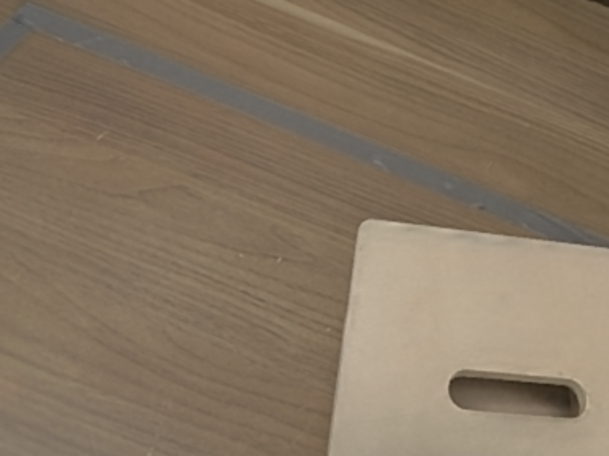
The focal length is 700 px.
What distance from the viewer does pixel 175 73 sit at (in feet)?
1.687

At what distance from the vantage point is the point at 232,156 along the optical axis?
48.3cm

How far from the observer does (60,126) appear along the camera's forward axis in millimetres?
491

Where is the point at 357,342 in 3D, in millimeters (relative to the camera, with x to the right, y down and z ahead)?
(25, 47, 306)

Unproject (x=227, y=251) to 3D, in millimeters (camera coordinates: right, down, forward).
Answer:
(-41, 12, 451)

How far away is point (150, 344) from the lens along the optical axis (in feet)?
1.393

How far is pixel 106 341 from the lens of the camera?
0.426 metres

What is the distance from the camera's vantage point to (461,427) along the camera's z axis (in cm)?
28.9

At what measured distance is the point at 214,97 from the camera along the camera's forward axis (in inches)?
19.89

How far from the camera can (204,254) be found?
450 millimetres

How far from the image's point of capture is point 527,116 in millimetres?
504
